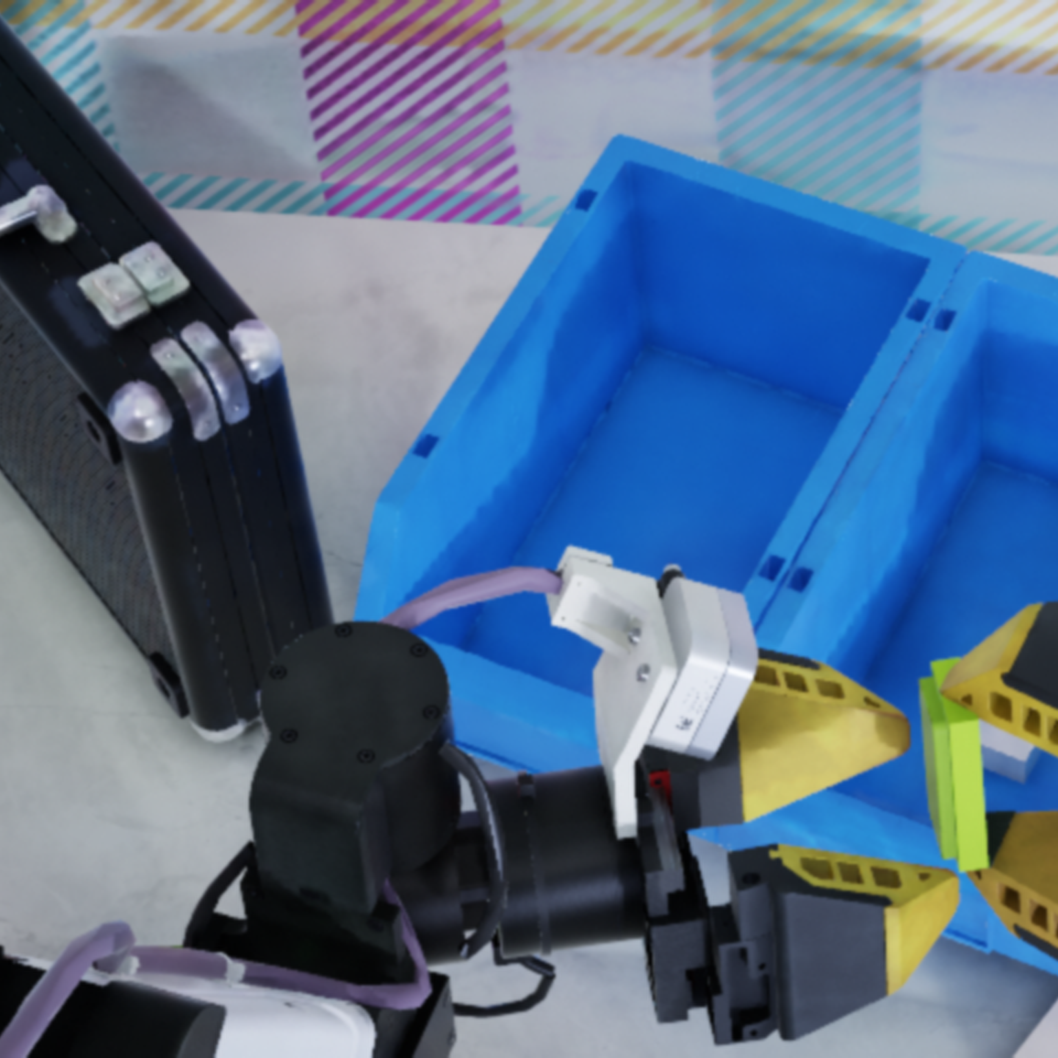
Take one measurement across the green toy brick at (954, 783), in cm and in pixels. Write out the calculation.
True size ≈ 7.1 cm
Edges: (945, 659), (961, 872)
Size in the image = √((961 - 945)² + (872 - 659)²) = 214 px
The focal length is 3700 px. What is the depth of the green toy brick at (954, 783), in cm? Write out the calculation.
Depth = focal length · true size / size in the image = 3700 · 7.1 / 214 = 122.8 cm
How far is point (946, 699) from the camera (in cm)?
116.6
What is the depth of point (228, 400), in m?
1.276
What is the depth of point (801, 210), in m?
1.443
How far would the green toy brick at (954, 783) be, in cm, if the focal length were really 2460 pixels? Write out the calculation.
Depth = focal length · true size / size in the image = 2460 · 7.1 / 214 = 81.6 cm
